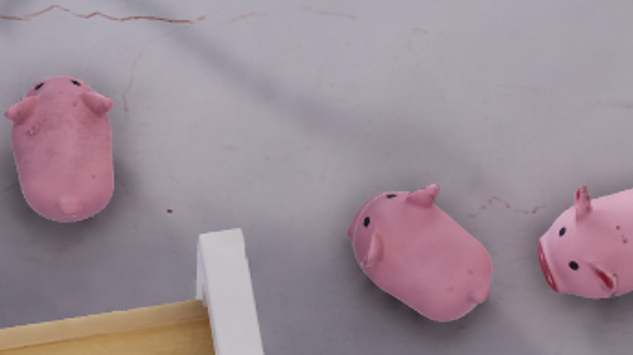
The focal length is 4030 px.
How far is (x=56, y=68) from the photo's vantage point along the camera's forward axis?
128.7 centimetres

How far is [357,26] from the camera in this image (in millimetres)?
1296

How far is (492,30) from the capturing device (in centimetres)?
129.8

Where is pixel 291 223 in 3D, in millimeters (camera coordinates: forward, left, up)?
(1272, 8, -15)

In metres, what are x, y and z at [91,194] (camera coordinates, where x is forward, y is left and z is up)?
(1.247, 0.070, -0.005)

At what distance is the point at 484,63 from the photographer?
1294 millimetres

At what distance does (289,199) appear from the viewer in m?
1.275

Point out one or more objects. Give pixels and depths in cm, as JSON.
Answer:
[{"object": "pink plastic toy", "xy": [459, 273], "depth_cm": 123.9}]

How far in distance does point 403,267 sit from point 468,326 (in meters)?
0.035

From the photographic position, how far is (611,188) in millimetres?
1281

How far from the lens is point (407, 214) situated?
1245 millimetres

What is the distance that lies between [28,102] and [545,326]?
0.176 metres

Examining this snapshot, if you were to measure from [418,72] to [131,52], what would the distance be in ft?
0.302

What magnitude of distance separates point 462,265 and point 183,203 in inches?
3.75

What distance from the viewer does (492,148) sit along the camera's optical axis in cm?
128.4
